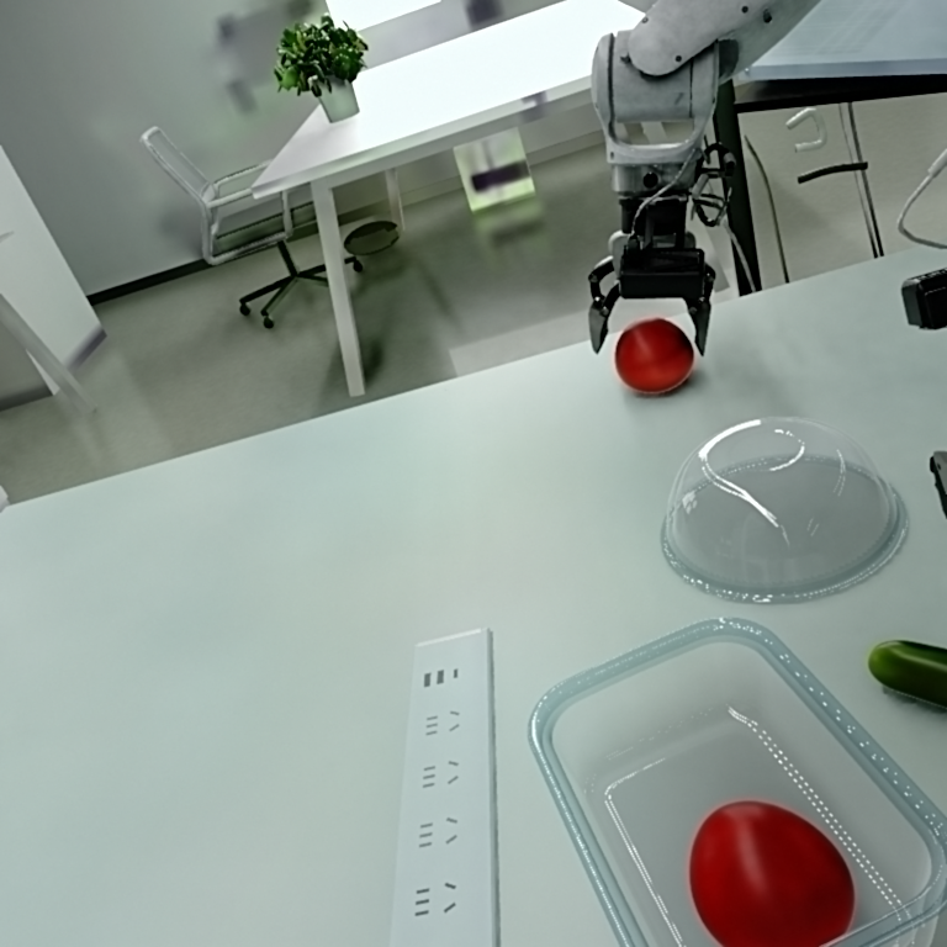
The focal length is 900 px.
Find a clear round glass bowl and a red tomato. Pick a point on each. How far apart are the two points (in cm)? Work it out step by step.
Clear round glass bowl: at (737, 529), depth ≈ 59.2 cm
Red tomato: at (668, 350), depth ≈ 83.7 cm
Difference across the image ≈ 15.1 cm
Depth difference = 83.7 − 59.2 = 24.5 cm
Distance = √(difference across the image² + depth difference²) = √(15.1² + 24.5²) = 28.8 cm
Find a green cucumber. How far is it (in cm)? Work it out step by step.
Location: (884, 661)
Opposite edges: (904, 694), (916, 642)
Apparent size = √((916 − 904)² + (694 − 642)²) = 53 px
True size ≈ 2.9 cm
Distance from the camera = focal length × true size ÷ apparent size = 900 × 2.9 ÷ 53 = 49.2 cm
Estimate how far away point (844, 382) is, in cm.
78.8
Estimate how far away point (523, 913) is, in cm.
46.4
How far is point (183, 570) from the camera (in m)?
0.869
